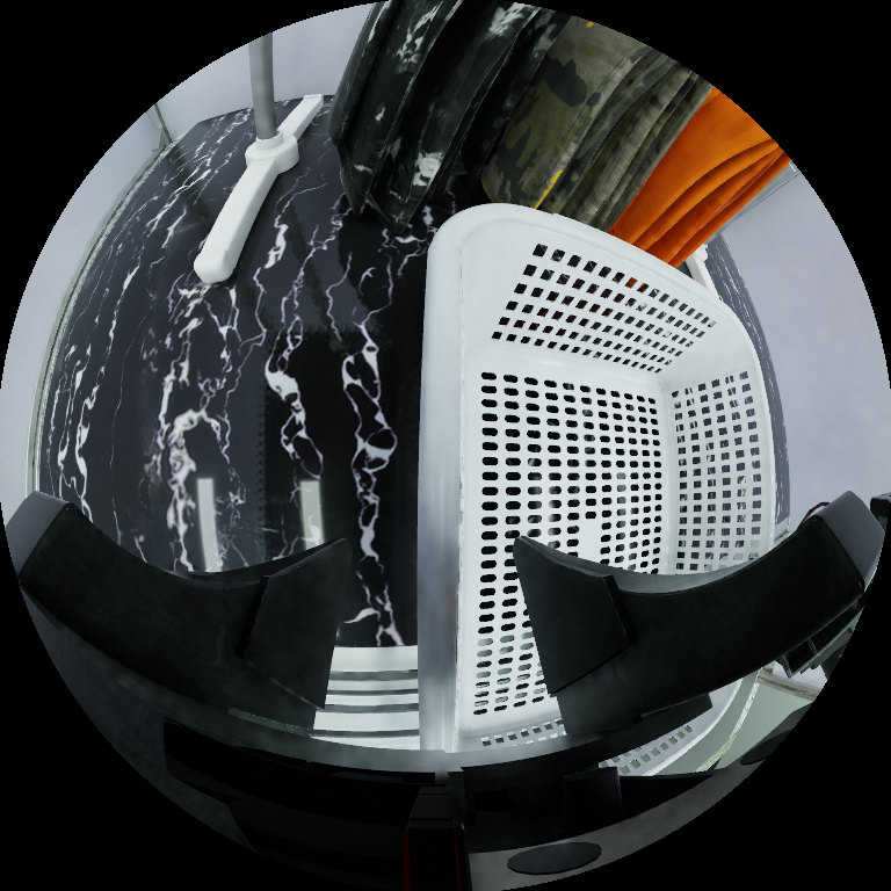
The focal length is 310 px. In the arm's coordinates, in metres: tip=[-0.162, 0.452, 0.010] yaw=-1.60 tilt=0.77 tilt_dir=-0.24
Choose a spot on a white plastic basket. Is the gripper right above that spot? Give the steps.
White plastic basket: at (472, 297)
Going straight down, the gripper lands at: (413, 518)
Error right in the image ≈ 0.023 m
Error up in the image ≈ 0.119 m
Image right, in the arm's axes = (cos(yaw), sin(yaw)) = (cos(-1.60), sin(-1.60)) = (-0.029, -1.000)
Image up, in the arm's axes = (-sin(yaw), cos(yaw)) = (1.000, -0.029)
Move = error right * image right + error up * image up = 0.023 * (-0.029, -1.000) + 0.119 * (1.000, -0.029) = (0.118, -0.026) m
Goal = tip + move = (-0.162, 0.452) + (0.118, -0.026) = (-0.044, 0.426) m
Distance to move = sqrt(0.118^2 + (-0.026)^2) = 0.121 m
Lined up (within 0.02 m)? 0.121 >= 0.02, so no
